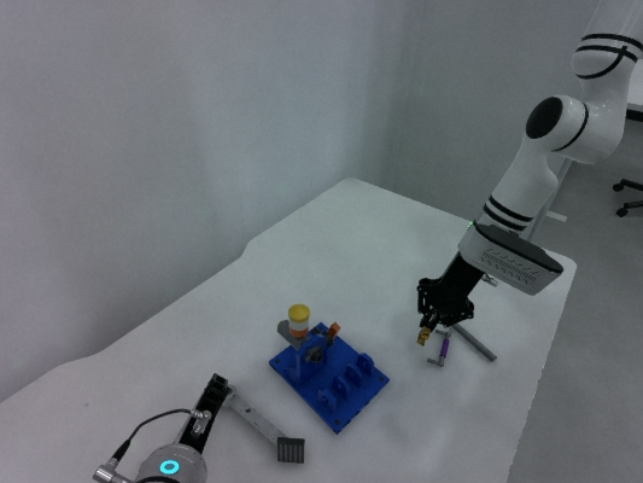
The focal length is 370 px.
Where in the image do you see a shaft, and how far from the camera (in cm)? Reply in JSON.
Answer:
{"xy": [480, 347], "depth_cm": 60.7}

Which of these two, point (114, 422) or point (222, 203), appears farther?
point (222, 203)

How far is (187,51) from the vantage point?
1.799ft

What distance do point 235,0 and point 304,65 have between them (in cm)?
20.7

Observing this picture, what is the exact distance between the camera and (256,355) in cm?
59.2

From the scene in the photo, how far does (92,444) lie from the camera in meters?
0.477

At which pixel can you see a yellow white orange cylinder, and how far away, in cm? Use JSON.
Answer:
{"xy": [297, 321], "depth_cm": 48.8}

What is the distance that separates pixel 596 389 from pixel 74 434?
1649 mm

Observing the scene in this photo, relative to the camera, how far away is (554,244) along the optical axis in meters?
2.077

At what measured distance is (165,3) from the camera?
1.627 ft

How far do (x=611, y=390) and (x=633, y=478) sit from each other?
31.3 centimetres

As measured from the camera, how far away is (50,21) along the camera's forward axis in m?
0.401

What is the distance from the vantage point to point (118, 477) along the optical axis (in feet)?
0.938

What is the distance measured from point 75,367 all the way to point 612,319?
200.5 cm

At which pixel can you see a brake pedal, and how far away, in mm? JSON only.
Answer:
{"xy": [282, 443], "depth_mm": 448}

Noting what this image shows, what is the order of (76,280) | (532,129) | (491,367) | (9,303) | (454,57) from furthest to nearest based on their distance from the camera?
(454,57) > (491,367) > (76,280) > (9,303) > (532,129)

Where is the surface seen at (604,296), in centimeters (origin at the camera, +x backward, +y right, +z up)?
(-176.8, 134.4, -26.1)

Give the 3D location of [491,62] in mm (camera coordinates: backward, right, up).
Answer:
(-943, 432, 456)

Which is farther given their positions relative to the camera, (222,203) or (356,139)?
(356,139)

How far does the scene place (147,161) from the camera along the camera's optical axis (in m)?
0.563
